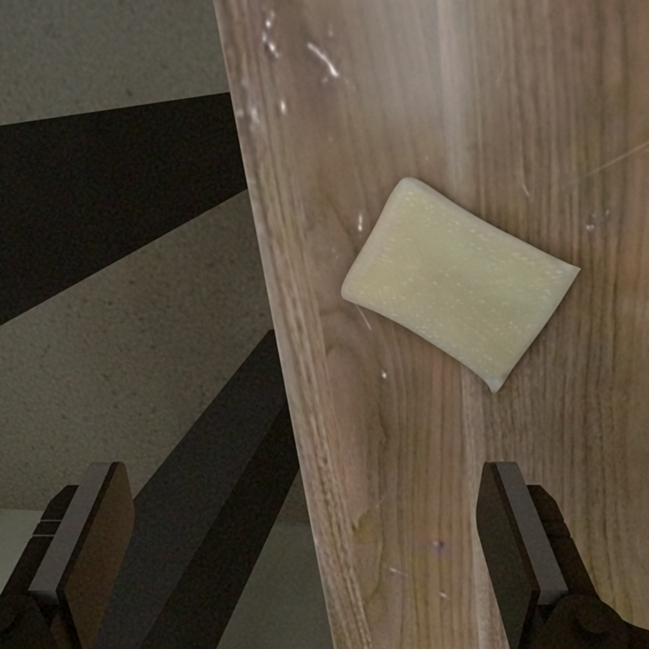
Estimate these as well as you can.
Along the gripper's pointing direction, the cream rectangular sheet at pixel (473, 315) lies ahead of the fingertips by 16.9cm.
To line up on the spot at pixel (465, 193), the camera view shows the gripper should go up.
Looking down the gripper's axis, the fingertips are behind the spot at pixel (286, 115) by 21.3cm.
